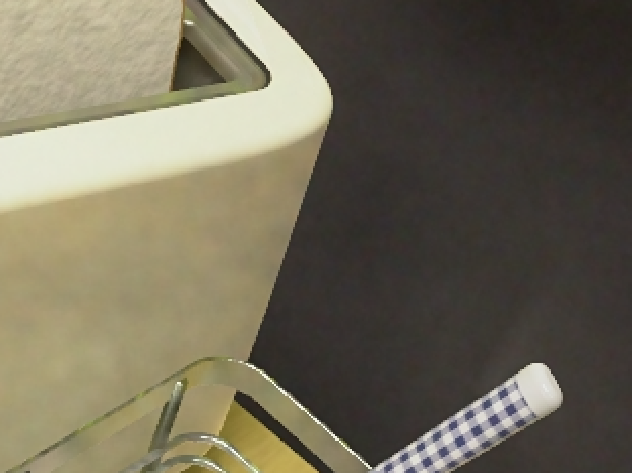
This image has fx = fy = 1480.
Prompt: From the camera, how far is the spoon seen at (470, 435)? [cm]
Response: Somewhere near 38.4 cm.

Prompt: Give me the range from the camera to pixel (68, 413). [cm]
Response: I'd estimate 43.0 cm.

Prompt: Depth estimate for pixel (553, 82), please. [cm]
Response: Roughly 57.0 cm from the viewpoint.

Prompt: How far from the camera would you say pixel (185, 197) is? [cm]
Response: Roughly 39.6 cm.

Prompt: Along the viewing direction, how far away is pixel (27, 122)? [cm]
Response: It's about 38.2 cm away.

